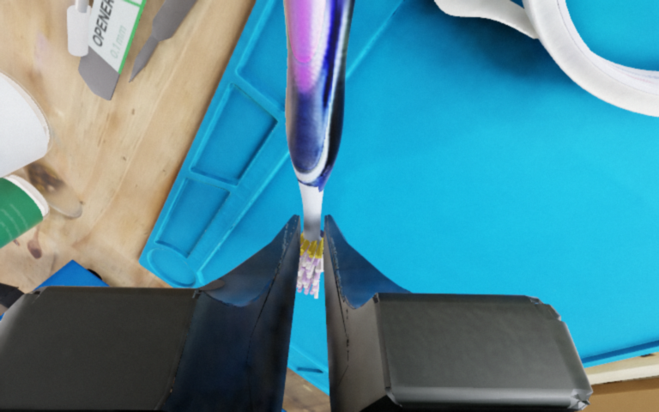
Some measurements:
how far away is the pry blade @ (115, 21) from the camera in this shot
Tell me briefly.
The camera is separated from the pry blade @ (115, 21) by 14.9 cm.
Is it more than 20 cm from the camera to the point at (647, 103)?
Nope.
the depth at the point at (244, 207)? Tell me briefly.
From the lens, the point at (244, 207) is about 19.5 cm away.
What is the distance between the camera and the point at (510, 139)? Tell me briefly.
The point at (510, 139) appears at a camera distance of 12.9 cm.
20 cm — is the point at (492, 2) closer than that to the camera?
Yep.
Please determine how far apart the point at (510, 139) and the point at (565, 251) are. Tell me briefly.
A string stretched from the point at (510, 139) to the point at (565, 251) would measure 6.1 cm.
